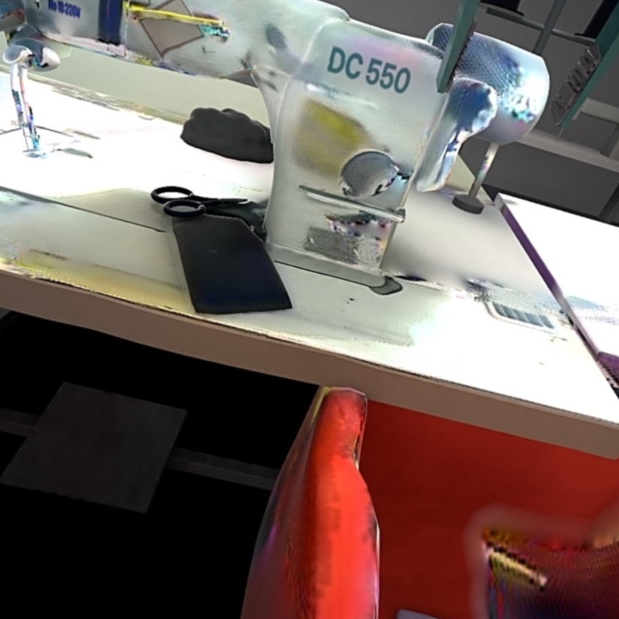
Would the white sewing machine at column 339, row 147 be more than 200 mm from the camera in this shot? Answer: Yep.
Along the optical axis, what's the offset from the thin yellow stick at column 205, row 22 to point column 276, row 403? Answer in a sentence. Answer: The range offset of point column 276, row 403 beyond the thin yellow stick at column 205, row 22 is 939 mm.
Order the scissors at column 160, row 200 and point column 200, row 360 by distance to the camera: which is closest? Answer in a sentence. Answer: Between the scissors at column 160, row 200 and point column 200, row 360, the one closer to the camera is the scissors at column 160, row 200.
Between the scissors at column 160, row 200 and the white sewing machine at column 339, row 147, how far is it? Answer in a sentence. Answer: The distance separating the white sewing machine at column 339, row 147 and the scissors at column 160, row 200 is roughly 209 mm.
Give the depth of point column 529, row 289 relative to the camera. Answer in a sentence. Answer: Point column 529, row 289 has a depth from the camera of 545 mm.
Find the distance between the black fabric pouch at column 225, row 258 and the camera. Answer in a sentence. Answer: Seen from the camera, the black fabric pouch at column 225, row 258 lies at a depth of 417 mm.
